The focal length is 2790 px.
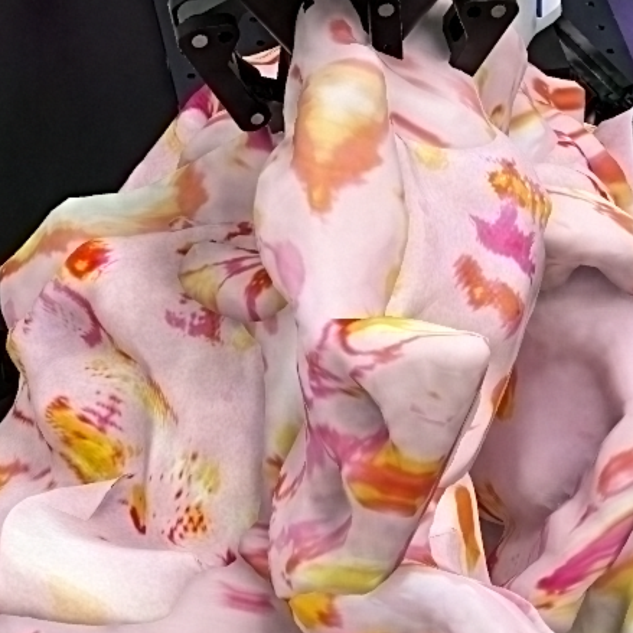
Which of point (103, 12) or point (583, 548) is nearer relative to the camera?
point (583, 548)

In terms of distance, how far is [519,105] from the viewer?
117.4cm

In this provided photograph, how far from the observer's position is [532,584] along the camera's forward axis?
3.753 feet

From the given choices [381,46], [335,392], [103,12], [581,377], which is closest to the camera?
[335,392]

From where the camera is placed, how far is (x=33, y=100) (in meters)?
1.84

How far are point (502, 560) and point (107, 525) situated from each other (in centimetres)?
19.7

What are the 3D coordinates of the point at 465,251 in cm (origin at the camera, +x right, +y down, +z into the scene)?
(5.6, -2.4, 105.1)

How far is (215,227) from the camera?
112.9cm

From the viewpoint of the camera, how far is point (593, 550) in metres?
1.13

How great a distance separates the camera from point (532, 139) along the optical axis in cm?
117.4

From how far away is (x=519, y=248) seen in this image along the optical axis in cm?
107.1

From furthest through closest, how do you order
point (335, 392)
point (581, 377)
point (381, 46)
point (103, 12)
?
1. point (103, 12)
2. point (581, 377)
3. point (381, 46)
4. point (335, 392)

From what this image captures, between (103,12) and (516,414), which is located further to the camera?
(103,12)

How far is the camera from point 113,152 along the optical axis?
1806mm

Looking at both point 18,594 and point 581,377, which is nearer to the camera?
point 18,594

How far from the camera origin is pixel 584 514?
44.72 inches

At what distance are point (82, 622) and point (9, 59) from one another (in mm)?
880

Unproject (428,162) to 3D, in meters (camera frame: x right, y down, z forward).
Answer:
(0.042, -0.058, 1.048)

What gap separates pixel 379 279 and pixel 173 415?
5.07 inches

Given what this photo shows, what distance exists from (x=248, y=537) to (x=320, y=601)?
76 mm

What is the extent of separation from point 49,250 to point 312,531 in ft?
0.66

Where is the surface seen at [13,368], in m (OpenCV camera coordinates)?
(-0.312, 0.054, 2.881)

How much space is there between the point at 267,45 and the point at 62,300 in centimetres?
75.0
